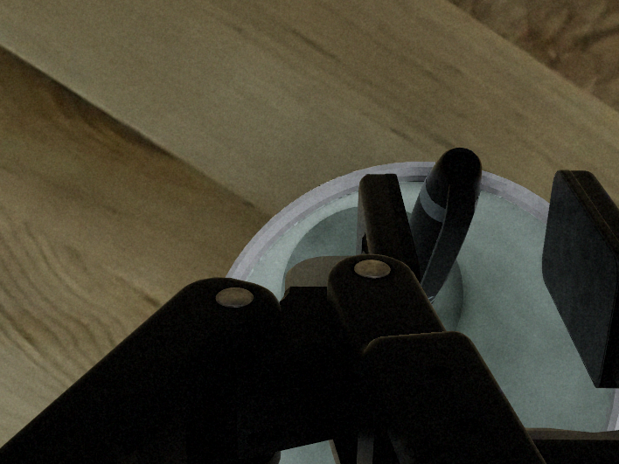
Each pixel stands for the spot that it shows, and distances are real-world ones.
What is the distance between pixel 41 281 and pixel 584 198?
0.640 ft

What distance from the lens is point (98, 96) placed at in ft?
0.963

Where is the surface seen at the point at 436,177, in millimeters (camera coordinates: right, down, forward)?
(23, -10, 176)

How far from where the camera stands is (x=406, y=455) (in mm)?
91

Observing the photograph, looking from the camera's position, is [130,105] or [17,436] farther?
[130,105]

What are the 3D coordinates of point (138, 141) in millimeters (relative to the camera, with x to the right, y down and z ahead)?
(-53, -28, 295)

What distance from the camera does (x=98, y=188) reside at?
11.68 inches

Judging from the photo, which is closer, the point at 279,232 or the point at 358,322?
the point at 358,322

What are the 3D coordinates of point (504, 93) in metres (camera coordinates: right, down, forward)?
(0.061, -0.043, 0.298)

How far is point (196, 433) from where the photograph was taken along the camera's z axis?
13.2 cm

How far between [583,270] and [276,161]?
158mm

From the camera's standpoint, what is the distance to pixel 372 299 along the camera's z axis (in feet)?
0.393

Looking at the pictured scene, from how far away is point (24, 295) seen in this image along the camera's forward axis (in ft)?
0.983

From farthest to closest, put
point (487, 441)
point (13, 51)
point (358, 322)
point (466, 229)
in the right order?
point (13, 51) > point (466, 229) > point (358, 322) > point (487, 441)

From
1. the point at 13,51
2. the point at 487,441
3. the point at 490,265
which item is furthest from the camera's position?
the point at 13,51

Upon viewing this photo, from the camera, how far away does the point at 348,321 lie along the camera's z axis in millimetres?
117

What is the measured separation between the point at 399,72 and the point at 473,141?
0.032 meters

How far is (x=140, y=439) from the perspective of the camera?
0.098 metres

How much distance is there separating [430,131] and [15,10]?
0.134 metres

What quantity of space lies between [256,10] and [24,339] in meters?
0.127

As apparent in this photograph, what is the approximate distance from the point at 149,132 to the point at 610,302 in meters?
0.187

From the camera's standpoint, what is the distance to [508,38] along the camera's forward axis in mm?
296

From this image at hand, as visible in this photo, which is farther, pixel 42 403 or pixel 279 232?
pixel 42 403
